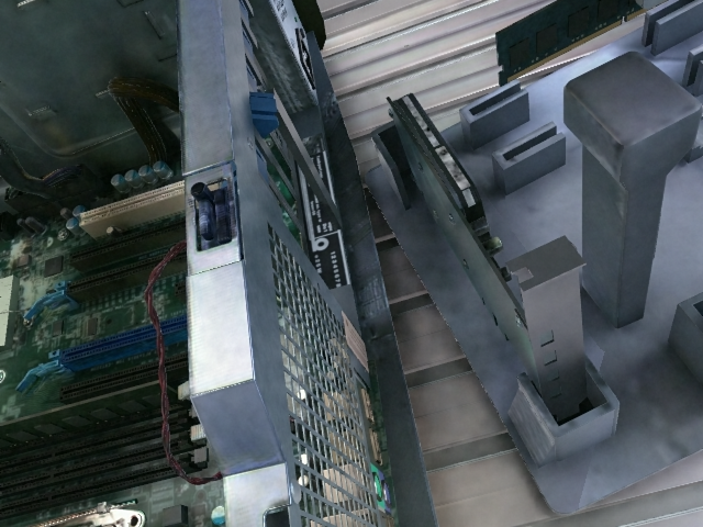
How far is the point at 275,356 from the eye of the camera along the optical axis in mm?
169

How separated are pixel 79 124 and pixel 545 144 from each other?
0.258 m

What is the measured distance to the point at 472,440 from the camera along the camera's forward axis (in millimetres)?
298

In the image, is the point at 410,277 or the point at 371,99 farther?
the point at 371,99

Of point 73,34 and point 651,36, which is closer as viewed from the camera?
point 73,34

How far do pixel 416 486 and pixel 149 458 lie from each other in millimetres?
125

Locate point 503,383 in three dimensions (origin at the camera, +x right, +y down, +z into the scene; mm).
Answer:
(70, 55, 298)

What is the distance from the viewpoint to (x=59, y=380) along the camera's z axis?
1.127ft

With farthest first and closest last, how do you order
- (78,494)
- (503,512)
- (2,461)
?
(2,461) > (78,494) > (503,512)

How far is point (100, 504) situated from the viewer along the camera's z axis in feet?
0.980

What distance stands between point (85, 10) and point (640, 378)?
1.010 ft

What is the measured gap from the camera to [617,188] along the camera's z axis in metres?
0.213

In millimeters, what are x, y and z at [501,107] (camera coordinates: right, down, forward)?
(80, -83, 344)

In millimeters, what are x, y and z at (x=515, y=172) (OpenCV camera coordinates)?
(84, -46, 331)

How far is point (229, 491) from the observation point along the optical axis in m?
0.152

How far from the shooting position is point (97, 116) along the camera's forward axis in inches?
14.51

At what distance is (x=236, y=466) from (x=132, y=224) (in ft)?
0.841

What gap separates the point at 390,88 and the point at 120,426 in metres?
0.254

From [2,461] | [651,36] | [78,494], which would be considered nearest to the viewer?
[78,494]

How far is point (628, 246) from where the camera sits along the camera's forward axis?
237 mm

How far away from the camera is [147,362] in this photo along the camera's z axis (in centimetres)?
32.0

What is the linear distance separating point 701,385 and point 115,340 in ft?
0.903
